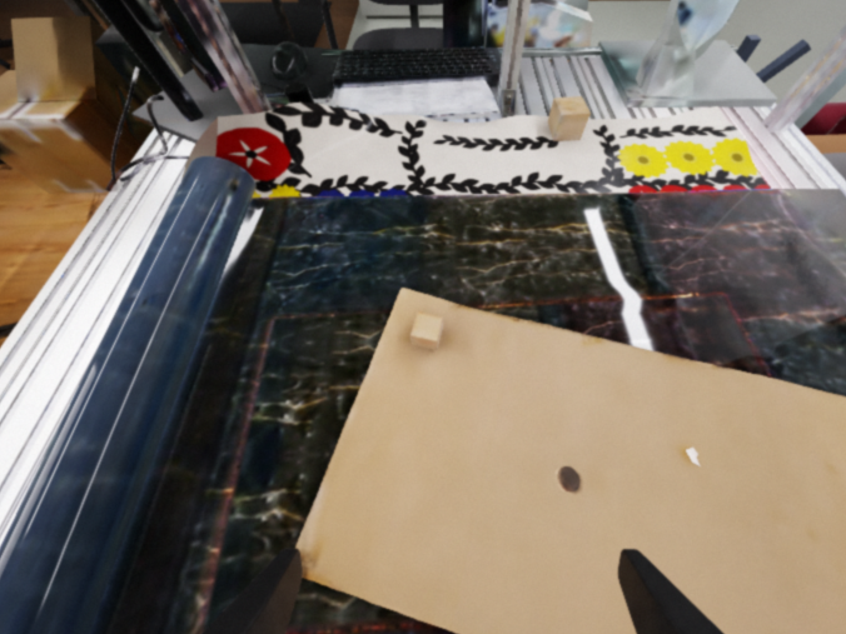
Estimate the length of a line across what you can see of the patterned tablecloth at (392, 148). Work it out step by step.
True size ≈ 89.3 cm
Opposite edges: (191, 151), (747, 145)
Apparent size = √((747 - 191)² + (151 - 145)²) = 556 px
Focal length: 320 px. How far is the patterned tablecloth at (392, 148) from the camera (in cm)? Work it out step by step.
Depth = focal length · true size / apparent size = 320 · 89.3 / 556 = 51.4 cm
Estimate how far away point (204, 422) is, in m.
0.337
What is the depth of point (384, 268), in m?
0.432
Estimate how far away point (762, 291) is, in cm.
41.4
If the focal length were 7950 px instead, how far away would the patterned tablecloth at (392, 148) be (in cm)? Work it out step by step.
Depth = focal length · true size / apparent size = 7950 · 89.3 / 556 = 1276.9 cm
